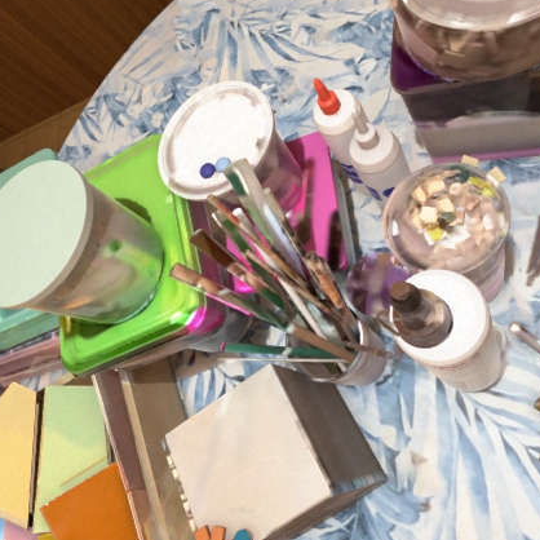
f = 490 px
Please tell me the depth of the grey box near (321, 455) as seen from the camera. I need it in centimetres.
34.5 centimetres.
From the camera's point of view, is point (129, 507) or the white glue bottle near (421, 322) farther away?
Point (129, 507).
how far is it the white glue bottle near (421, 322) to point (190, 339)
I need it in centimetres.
22.7 centimetres.
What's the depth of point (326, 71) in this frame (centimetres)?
62.0 centimetres.
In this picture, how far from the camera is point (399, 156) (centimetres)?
41.2 centimetres.
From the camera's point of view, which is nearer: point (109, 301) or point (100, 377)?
Point (109, 301).
